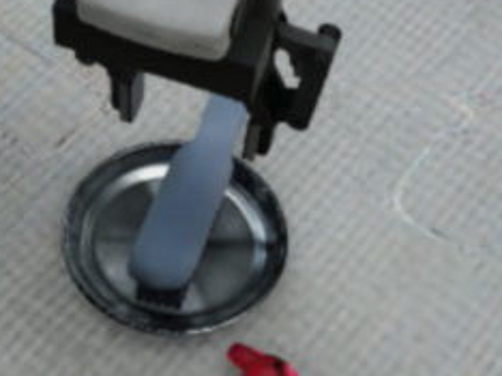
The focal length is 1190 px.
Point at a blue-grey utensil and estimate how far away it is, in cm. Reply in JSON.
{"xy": [204, 175], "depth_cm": 73.0}
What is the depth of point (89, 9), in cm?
47.7
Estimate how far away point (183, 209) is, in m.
0.716
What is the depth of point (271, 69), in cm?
61.5
